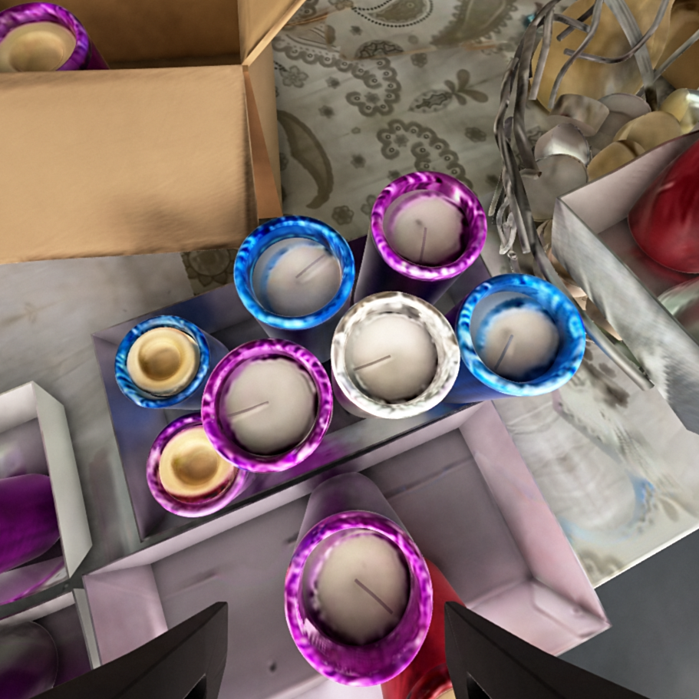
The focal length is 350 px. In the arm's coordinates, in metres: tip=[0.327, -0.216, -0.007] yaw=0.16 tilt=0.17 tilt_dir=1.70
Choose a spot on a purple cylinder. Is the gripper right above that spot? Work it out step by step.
Purple cylinder: at (348, 579)
Where the gripper would land: (335, 559)
Offset right in the picture: about 0.006 m
Offset up in the picture: about -0.006 m
Picture right, in the arm's axes = (cos(yaw), sin(yaw)) = (cos(0.16), sin(0.16)) = (0.987, 0.159)
Picture up, in the arm's axes = (-sin(yaw), cos(yaw)) = (-0.159, 0.987)
Move = offset right * picture right + offset up * picture up = 0.006 * (0.987, 0.159) + (-0.006) * (-0.159, 0.987) = (0.007, -0.005) m
New position = tip + move = (0.327, -0.216) + (0.007, -0.005) = (0.334, -0.221) m
Length of the move = sqrt(0.007^2 + (-0.005)^2) = 0.009 m
Lined up (within 0.02 m)? 0.009 < 0.02, so yes
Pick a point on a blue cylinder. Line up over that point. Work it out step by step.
Blue cylinder: at (529, 344)
Where the gripper would land: (335, 559)
Offset right in the picture: about 0.084 m
Offset up in the picture: about 0.083 m
Picture right, in the arm's axes = (cos(yaw), sin(yaw)) = (cos(0.16), sin(0.16)) = (0.987, 0.159)
Picture up, in the arm's axes = (-sin(yaw), cos(yaw)) = (-0.159, 0.987)
Move = offset right * picture right + offset up * picture up = 0.084 * (0.987, 0.159) + 0.083 * (-0.159, 0.987) = (0.070, 0.095) m
New position = tip + move = (0.327, -0.216) + (0.070, 0.095) = (0.397, -0.121) m
Length of the move = sqrt(0.070^2 + 0.095^2) = 0.118 m
Lined up before moving (within 0.02 m)? 0.118 >= 0.02, so no
